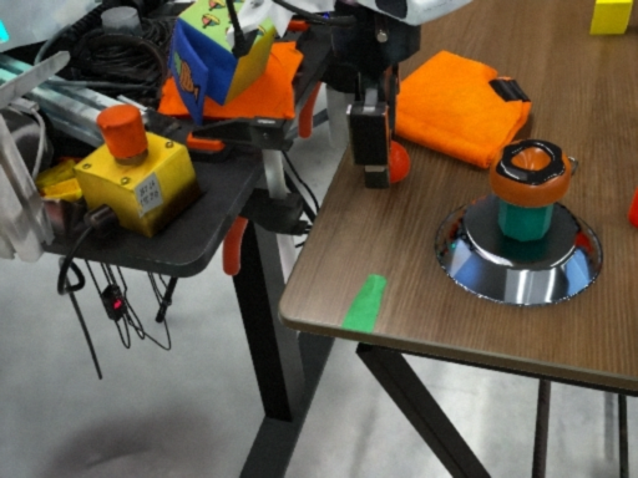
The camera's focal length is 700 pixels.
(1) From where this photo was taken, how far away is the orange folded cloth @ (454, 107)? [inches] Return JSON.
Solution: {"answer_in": 28.0}
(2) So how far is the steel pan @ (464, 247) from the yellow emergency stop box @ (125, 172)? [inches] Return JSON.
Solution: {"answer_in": 11.7}
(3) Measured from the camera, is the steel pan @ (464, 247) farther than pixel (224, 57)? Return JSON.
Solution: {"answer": false}
